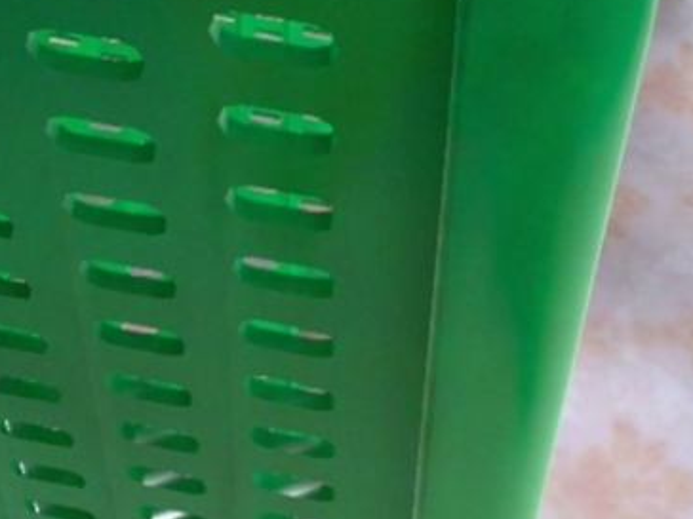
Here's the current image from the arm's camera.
(1) Identify whichever of point <589, 316> and point <204, 37> lies farther from the camera.
Solution: Point <589, 316>.
(2) How far off is point <404, 65> from point <374, 419> in cm?
Solution: 3.8 centimeters.
(3) Tell me the distance between point <610, 398> and point <589, 316>. Report lengths in cm.
Solution: 4.1 centimeters.
(4) how far apart point <204, 37> and point <532, 354>
Report lengths in cm.
Solution: 2.7 centimeters.
(5) At what distance from the camera does point <198, 257> appear in cm?
Solution: 9.9 centimeters.
(6) How far into the scene is point <374, 419>, counting from the camera in cm?
Solution: 11.1 centimeters.
(7) distance camera point <610, 398>
Report lengths in cm.
Solution: 55.2 centimeters.
